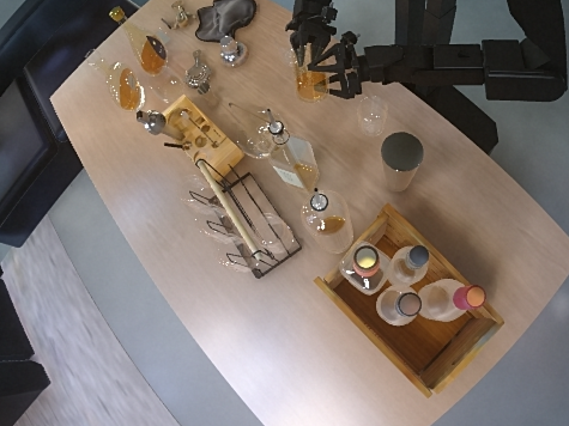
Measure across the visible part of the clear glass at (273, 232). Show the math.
Real size: about 5.9 cm
Endpoints: (261, 245), (283, 222)
Size in pixels = sqrt((283 - 261)^2 + (245 - 222)^2) = 32 px
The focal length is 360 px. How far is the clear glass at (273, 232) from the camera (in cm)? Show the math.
Distance = focal length * real size / size in pixels = 360 * 5.9 / 32 = 66.4 cm
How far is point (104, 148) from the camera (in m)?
1.065
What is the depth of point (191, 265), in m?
0.865
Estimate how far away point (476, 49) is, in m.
0.581
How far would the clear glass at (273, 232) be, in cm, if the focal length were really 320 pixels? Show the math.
Distance = focal length * real size / size in pixels = 320 * 5.9 / 32 = 59.0 cm
